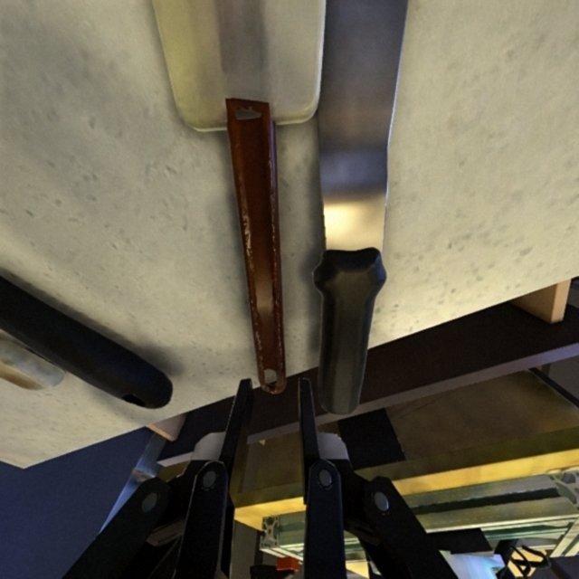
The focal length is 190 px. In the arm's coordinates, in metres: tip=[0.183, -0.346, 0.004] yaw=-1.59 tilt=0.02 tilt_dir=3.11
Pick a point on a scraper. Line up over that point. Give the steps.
Scraper: pixel (216, 61)
Spot straight below the gripper: (277, 365)
Gap right in the image ≈ -0.015 m
Gap up in the image ≈ 0.143 m
Image right, in the arm's axes = (cos(yaw), sin(yaw)) = (cos(-1.59), sin(-1.59)) = (-0.019, -1.000)
Image up, in the arm's axes = (-sin(yaw), cos(yaw)) = (1.000, -0.019)
Move = gap right × image right + gap up × image up = -0.015 × (-0.019, -1.000) + 0.143 × (1.000, -0.019) = (0.143, 0.012) m
New position = tip + move = (0.183, -0.346) + (0.143, 0.012) = (0.326, -0.334) m
Distance to move = √(0.143² + 0.012²) = 0.144 m
Lined up before the move (within 0.02 m)? 0.144 ≥ 0.02, so no
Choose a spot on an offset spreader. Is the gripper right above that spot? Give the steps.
Offset spreader: pixel (365, 111)
Spot straight below the gripper: (277, 365)
Gap right in the image ≈ 0.036 m
Gap up in the image ≈ 0.133 m
Image right, in the arm's axes = (cos(yaw), sin(yaw)) = (cos(-1.59), sin(-1.59)) = (-0.019, -1.000)
Image up, in the arm's axes = (-sin(yaw), cos(yaw)) = (1.000, -0.019)
Move = gap right × image right + gap up × image up = 0.036 × (-0.019, -1.000) + 0.133 × (1.000, -0.019) = (0.132, -0.039) m
New position = tip + move = (0.183, -0.346) + (0.132, -0.039) = (0.315, -0.385) m
Distance to move = √(0.132² + (-0.039)²) = 0.138 m
Lined up (within 0.02 m)? 0.138 ≥ 0.02, so no
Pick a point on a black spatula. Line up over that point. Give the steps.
Black spatula: pixel (36, 327)
Spot straight below the gripper: (277, 365)
Gap right in the image ≈ -0.129 m
Gap up in the image ≈ 0.042 m
Image right, in the arm's axes = (cos(yaw), sin(yaw)) = (cos(-1.59), sin(-1.59)) = (-0.019, -1.000)
Image up, in the arm's axes = (-sin(yaw), cos(yaw)) = (1.000, -0.019)
Move = gap right × image right + gap up × image up = -0.129 × (-0.019, -1.000) + 0.042 × (1.000, -0.019) = (0.044, 0.128) m
New position = tip + move = (0.183, -0.346) + (0.044, 0.128) = (0.227, -0.218) m
Distance to move = √(0.044² + 0.128²) = 0.135 m
Lined up before the move (within 0.02 m)? 0.135 ≥ 0.02, so no
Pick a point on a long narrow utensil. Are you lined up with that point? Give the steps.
Long narrow utensil: pixel (37, 377)
Spot straight below the gripper: (277, 365)
Gap right in the image ≈ -0.167 m
Gap up in the image ≈ -0.008 m
Image right, in the arm's axes = (cos(yaw), sin(yaw)) = (cos(-1.59), sin(-1.59)) = (-0.019, -1.000)
Image up, in the arm's axes = (-sin(yaw), cos(yaw)) = (1.000, -0.019)
Move = gap right × image right + gap up × image up = -0.167 × (-0.019, -1.000) + (-0.008) × (1.000, -0.019) = (-0.005, 0.167) m
New position = tip + move = (0.183, -0.346) + (-0.005, 0.167) = (0.178, -0.179) m
Distance to move = √((-0.005)² + 0.167²) = 0.167 m
Lined up (within 0.02 m)? 0.167 ≥ 0.02, so no
